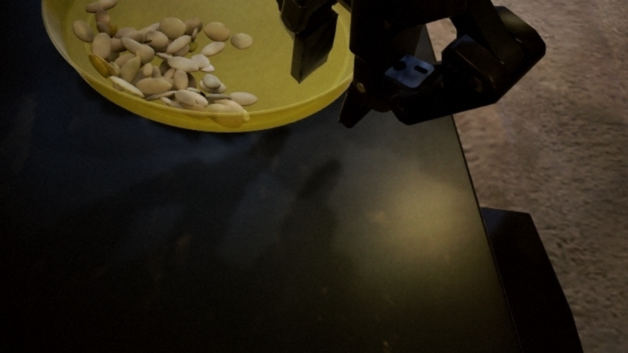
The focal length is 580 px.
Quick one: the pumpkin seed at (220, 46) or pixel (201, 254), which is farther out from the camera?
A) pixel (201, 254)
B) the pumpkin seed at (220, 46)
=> B
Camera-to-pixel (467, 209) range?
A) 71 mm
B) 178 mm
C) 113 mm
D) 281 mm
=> D
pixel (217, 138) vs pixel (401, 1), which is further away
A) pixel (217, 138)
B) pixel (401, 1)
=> A
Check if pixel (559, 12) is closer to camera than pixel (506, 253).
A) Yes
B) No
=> B
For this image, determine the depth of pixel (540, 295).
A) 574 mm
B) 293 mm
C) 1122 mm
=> A
